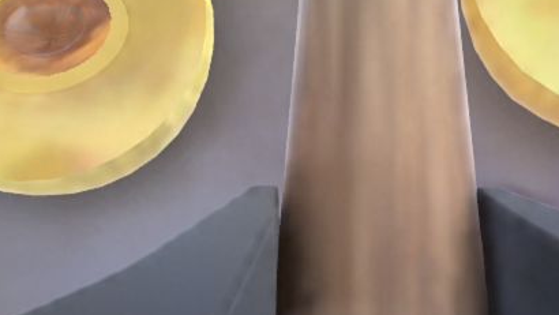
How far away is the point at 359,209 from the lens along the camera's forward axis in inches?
2.69

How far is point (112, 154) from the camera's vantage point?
0.473 feet

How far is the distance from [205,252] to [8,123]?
0.359ft

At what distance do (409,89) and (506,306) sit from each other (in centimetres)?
2.1

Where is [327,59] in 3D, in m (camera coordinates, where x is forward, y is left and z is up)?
(0.077, -0.005, 0.009)

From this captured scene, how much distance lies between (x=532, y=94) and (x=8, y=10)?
0.330 ft

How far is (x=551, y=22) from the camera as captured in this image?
145 millimetres

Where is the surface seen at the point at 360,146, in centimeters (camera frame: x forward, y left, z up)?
(7.1, -0.7, 0.1)

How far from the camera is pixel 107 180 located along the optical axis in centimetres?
15.0

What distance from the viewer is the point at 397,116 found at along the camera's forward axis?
0.072 metres

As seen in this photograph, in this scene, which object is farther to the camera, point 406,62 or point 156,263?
point 406,62

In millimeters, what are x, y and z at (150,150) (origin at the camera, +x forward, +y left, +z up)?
(148, 24, 1)

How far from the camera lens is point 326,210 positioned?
7.0 cm

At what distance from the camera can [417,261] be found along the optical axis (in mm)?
66

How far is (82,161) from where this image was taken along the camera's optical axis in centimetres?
14.4

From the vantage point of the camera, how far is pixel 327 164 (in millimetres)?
72

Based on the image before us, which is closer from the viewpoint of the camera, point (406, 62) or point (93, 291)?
point (93, 291)

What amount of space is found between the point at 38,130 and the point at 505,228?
0.341 ft

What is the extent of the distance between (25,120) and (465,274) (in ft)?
0.336

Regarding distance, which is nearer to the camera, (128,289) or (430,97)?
(128,289)
